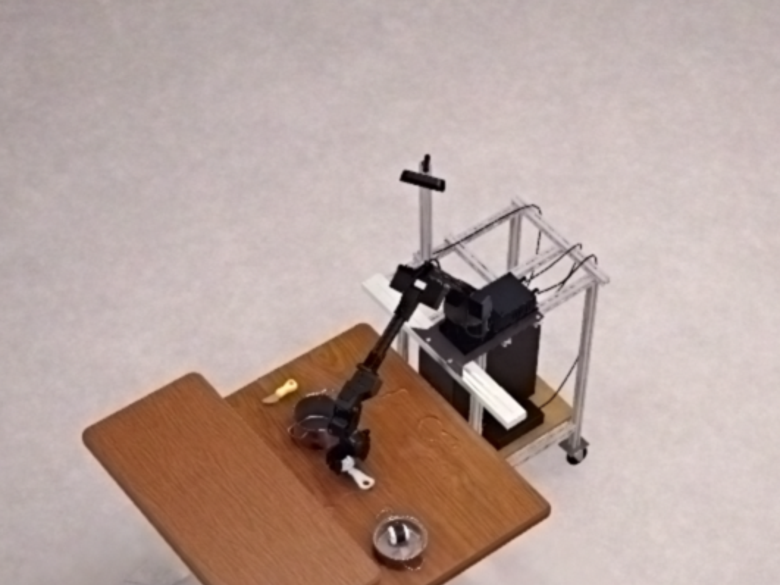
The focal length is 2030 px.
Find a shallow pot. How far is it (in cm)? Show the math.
Location: (384, 548)
Edges: (373, 535), (425, 544)
Apparent size = √((425 − 373)² + (544 − 535)²) = 53 px
Physical size ≈ 10.1 cm
Distance from the camera = focal length × physical size / apparent size = 2030 × 10.1 / 53 = 386.8 cm
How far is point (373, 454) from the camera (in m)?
3.97
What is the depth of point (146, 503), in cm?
369.8
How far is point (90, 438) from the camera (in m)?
3.79
